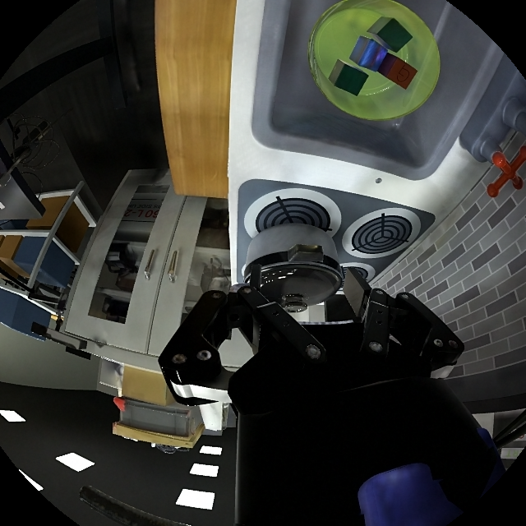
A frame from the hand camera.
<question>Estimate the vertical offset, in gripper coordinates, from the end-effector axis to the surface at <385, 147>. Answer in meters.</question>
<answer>up 0.113</answer>
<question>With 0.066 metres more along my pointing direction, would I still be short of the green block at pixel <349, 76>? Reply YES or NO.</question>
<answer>NO</answer>
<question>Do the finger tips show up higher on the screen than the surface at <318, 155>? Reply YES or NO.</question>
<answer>NO</answer>
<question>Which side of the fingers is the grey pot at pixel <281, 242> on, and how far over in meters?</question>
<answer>left 0.013</answer>
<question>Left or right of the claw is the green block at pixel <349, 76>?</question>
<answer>right</answer>
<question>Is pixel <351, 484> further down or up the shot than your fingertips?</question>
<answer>down</answer>
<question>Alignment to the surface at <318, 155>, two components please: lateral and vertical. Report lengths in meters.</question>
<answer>right 0.016, up 0.095</answer>
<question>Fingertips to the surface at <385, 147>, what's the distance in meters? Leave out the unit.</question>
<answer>0.150</answer>
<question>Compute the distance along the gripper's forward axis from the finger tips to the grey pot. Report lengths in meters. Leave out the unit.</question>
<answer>0.069</answer>
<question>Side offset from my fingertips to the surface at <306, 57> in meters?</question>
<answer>right 0.009</answer>
